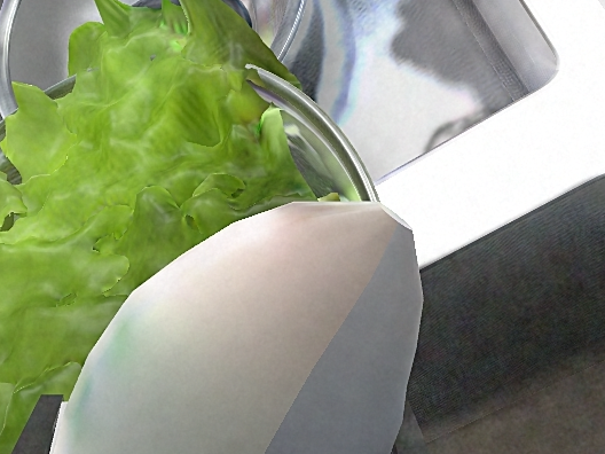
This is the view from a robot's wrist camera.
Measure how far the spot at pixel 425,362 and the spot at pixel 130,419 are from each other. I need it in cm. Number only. 39.5
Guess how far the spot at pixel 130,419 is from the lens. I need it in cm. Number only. 13.7
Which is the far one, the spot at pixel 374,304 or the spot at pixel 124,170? spot at pixel 124,170
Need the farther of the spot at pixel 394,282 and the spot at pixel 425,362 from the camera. spot at pixel 425,362
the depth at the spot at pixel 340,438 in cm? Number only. 14.3
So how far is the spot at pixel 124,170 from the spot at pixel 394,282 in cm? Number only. 28.3
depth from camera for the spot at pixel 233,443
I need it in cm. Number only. 13.8
